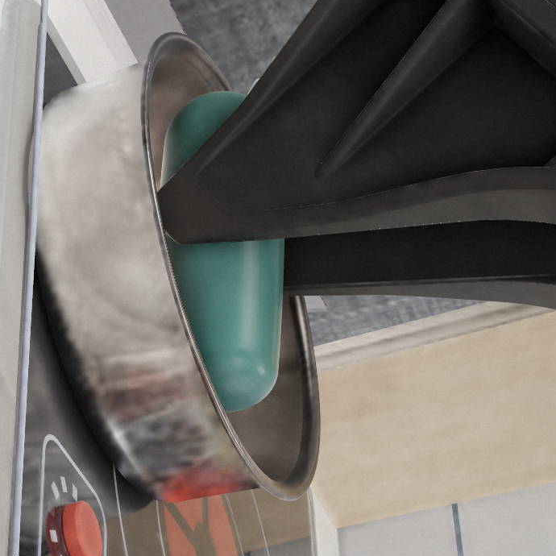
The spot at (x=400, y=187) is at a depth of 369 mm.
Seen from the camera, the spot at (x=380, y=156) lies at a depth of 373 mm.
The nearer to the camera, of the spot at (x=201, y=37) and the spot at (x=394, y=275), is the spot at (x=394, y=275).
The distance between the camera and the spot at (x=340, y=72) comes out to 383 mm.
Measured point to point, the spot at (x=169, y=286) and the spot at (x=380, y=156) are 51 mm apart.
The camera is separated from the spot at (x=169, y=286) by 353 mm.
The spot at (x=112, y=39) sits 474 mm from the camera.
